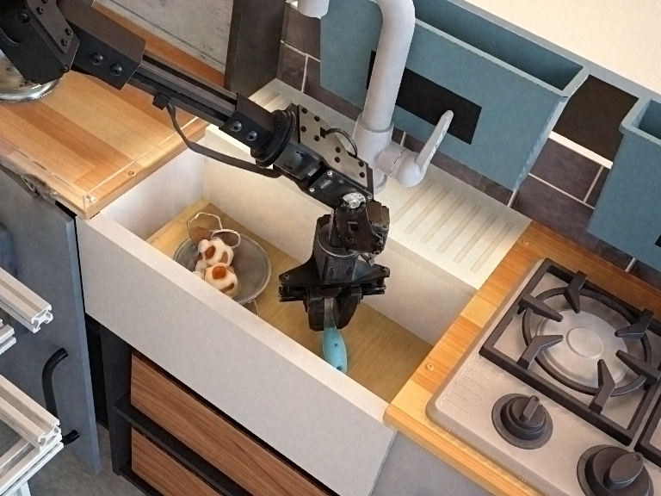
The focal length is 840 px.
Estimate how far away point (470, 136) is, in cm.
75.9
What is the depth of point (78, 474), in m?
1.13
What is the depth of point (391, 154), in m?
0.77
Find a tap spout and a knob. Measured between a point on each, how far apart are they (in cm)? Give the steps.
Tap spout: at (388, 65), depth ~ 71.2 cm
Knob: at (532, 415), depth ~ 63.4 cm
Gap across the image ~ 30.1 cm
Depth gap = 71.2 - 63.4 = 7.8 cm
Total distance = sqrt(gap across the image**2 + depth gap**2) = sqrt(30.1**2 + 7.8**2) = 31.1 cm
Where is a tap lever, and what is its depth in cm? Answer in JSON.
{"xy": [410, 165], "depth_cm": 76.5}
